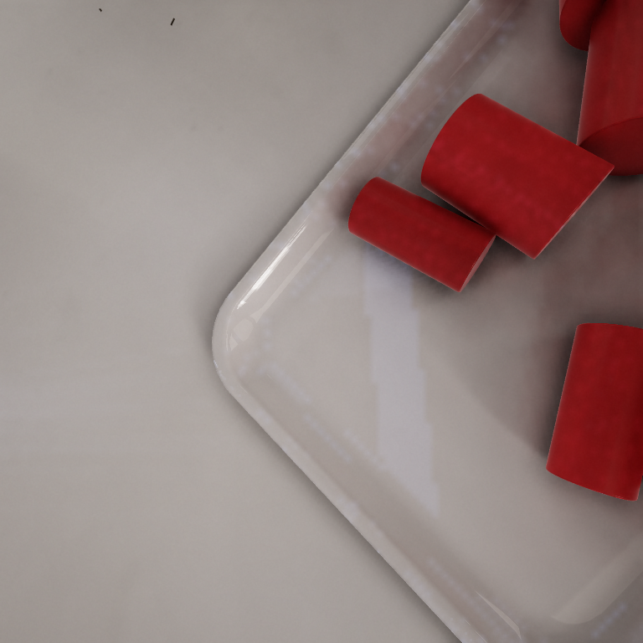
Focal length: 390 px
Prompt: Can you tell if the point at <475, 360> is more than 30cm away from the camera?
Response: No.

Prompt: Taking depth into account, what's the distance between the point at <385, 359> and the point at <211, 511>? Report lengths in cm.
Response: 10.1

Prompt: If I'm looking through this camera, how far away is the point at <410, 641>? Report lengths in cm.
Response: 14.4

